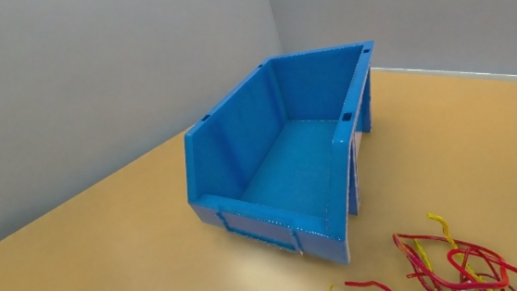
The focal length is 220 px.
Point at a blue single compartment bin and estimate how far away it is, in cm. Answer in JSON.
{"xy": [287, 183], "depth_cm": 27.9}
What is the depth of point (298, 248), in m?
0.18
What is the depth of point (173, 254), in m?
0.25
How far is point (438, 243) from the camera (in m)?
0.18
